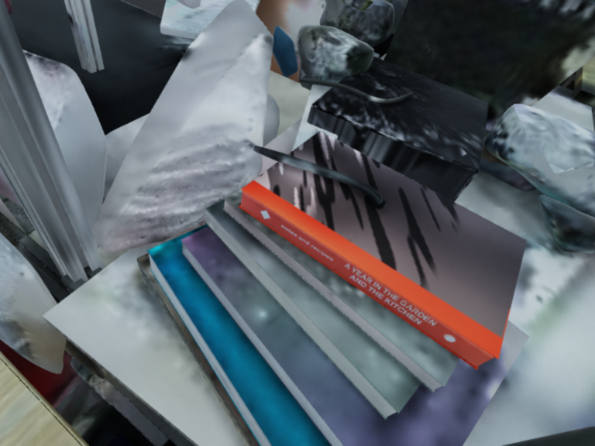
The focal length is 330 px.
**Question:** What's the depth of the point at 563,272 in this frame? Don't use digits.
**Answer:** Fifty-six centimetres

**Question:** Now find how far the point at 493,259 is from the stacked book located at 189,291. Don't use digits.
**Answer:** Twenty-seven centimetres

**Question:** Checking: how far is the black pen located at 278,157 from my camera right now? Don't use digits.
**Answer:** Thirty-two centimetres

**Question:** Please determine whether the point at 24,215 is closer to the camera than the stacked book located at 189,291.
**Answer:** No

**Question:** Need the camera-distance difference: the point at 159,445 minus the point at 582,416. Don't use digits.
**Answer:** Thirty-two centimetres

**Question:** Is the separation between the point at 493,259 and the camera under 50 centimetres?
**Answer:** Yes

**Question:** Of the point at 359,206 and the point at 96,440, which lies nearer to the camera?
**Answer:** The point at 359,206

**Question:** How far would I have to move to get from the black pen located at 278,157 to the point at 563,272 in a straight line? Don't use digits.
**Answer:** Fifty centimetres

